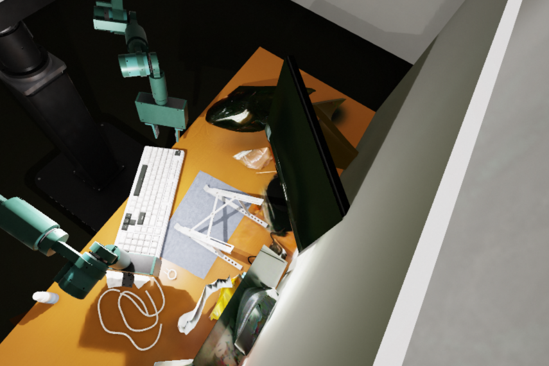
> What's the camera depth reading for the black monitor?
752 millimetres
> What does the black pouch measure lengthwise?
162 millimetres
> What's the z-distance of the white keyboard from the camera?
977 millimetres
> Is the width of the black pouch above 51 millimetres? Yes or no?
yes
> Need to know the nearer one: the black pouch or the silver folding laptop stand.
the black pouch
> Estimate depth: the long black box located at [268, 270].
798 millimetres
